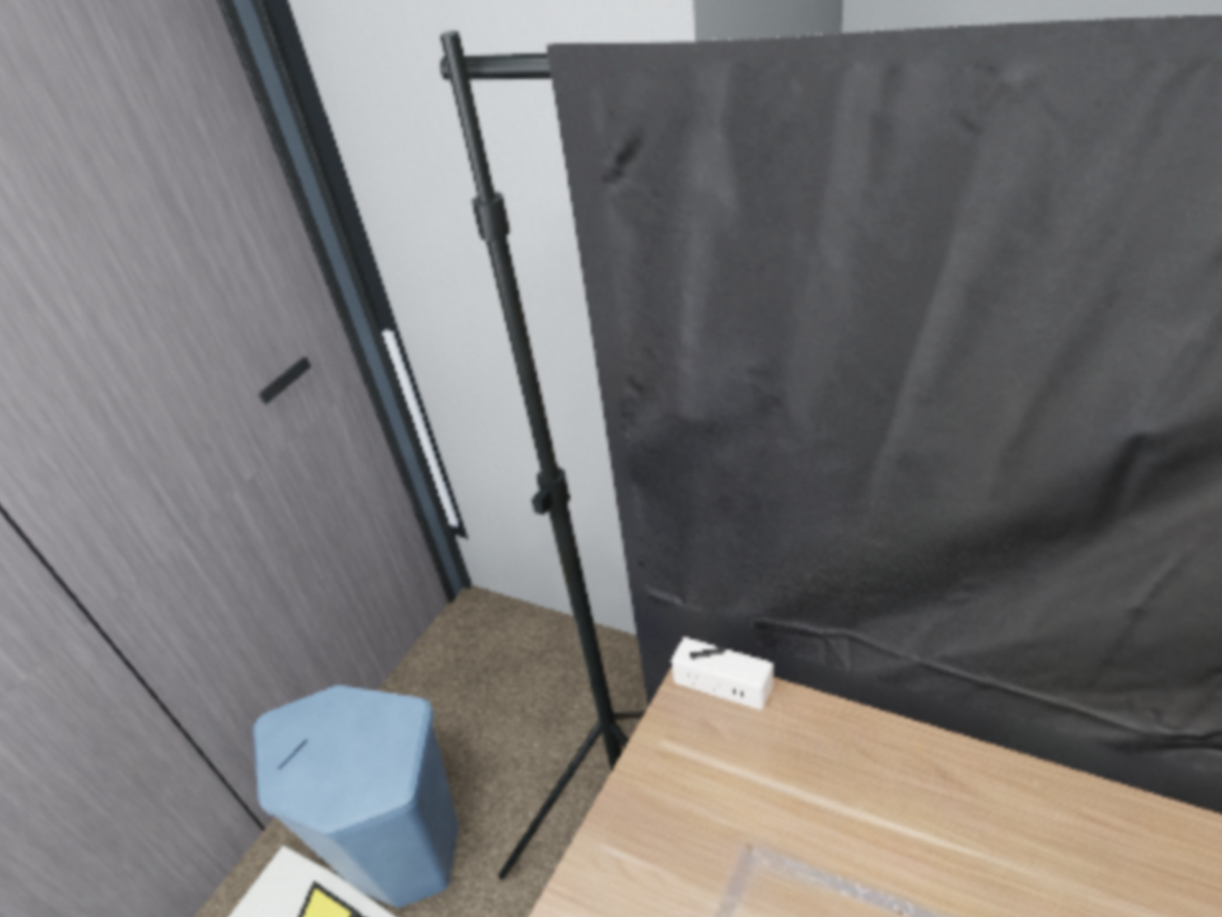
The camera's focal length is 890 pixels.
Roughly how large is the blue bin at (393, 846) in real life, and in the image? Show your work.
Real size ≈ 46.6 cm
Edge pixels: (331, 687), (377, 898)
Apparent size = √((377 - 331)² + (898 - 687)²) = 216 px
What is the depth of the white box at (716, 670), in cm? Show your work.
Real size ≈ 13.9 cm
Edge pixels: (673, 657), (770, 687)
Apparent size = √((770 - 673)² + (687 - 657)²) = 102 px
Depth = focal length × real size / apparent size = 890 × 13.9 / 102 = 121.3 cm
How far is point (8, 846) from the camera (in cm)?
153.6
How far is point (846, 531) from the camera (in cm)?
106.7
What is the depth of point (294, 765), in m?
1.683
